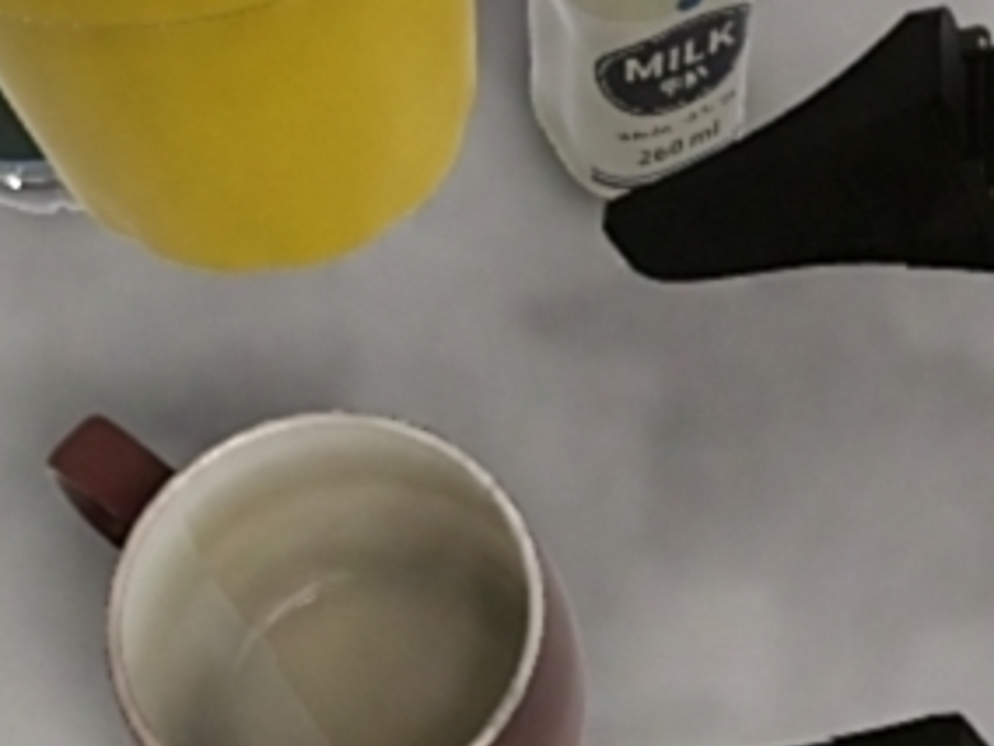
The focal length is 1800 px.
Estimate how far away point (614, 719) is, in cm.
41.0
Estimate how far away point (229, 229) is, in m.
0.189
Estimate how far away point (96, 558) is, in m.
0.417
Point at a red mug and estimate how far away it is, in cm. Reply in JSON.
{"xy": [383, 740], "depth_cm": 40.0}
